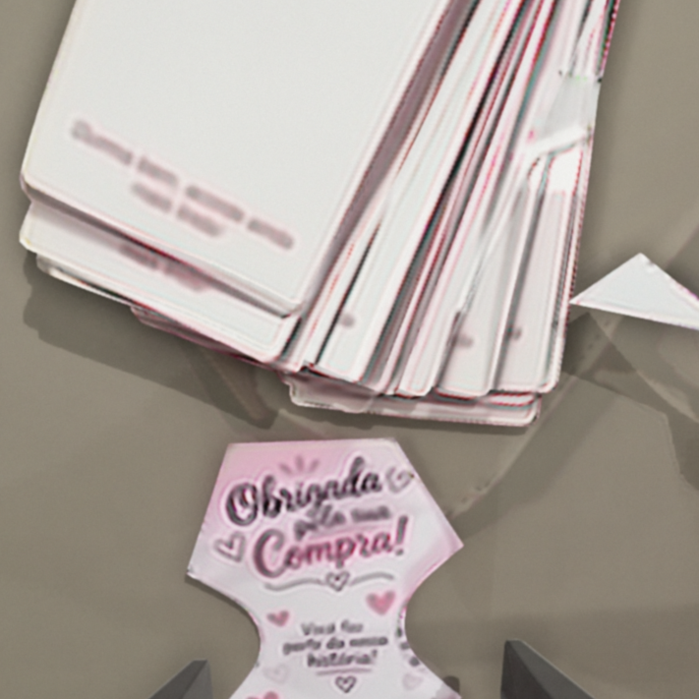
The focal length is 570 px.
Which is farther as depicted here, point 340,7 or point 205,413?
point 205,413

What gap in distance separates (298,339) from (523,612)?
2.82 inches

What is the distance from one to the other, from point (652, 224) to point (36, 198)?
3.70 inches

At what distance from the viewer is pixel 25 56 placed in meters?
0.09

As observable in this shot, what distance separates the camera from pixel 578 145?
88 millimetres

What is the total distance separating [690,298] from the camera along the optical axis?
0.09 meters

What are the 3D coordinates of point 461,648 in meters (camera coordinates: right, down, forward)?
(0.023, 0.061, 0.112)

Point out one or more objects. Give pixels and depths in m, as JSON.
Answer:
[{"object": "care card", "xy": [225, 36], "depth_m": 0.079}]

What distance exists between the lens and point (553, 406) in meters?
0.10

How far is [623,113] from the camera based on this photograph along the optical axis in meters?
0.09

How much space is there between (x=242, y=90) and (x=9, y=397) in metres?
0.07

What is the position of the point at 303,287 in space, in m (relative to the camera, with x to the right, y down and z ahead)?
(-0.007, -0.009, 0.086)

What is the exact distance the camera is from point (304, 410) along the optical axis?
0.331ft

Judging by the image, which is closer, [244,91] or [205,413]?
[244,91]

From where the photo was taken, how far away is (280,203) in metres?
0.08

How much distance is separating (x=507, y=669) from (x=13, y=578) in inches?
3.68

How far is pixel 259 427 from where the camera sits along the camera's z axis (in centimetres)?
10.2
